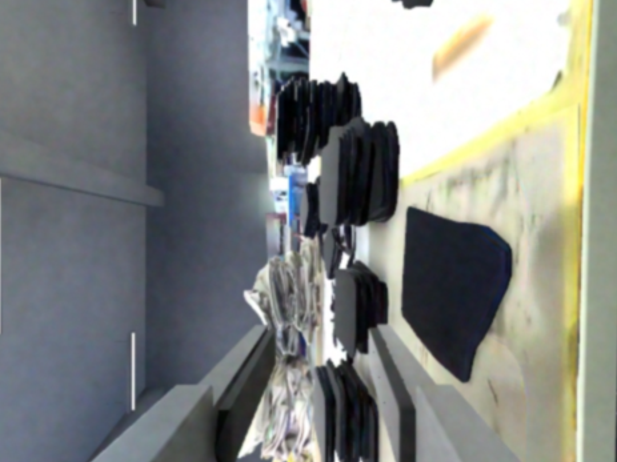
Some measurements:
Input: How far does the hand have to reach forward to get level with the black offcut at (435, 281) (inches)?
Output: 7.8
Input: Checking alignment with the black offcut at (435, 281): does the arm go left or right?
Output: right
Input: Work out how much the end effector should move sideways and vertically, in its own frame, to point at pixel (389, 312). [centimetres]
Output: right: 8.3 / down: 7.6
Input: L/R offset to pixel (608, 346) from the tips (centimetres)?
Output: right: 15.4
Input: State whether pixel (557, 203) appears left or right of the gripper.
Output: right
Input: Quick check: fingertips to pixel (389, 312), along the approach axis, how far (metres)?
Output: 0.313
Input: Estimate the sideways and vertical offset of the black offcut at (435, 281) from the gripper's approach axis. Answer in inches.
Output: right: 4.1 / down: 0.5
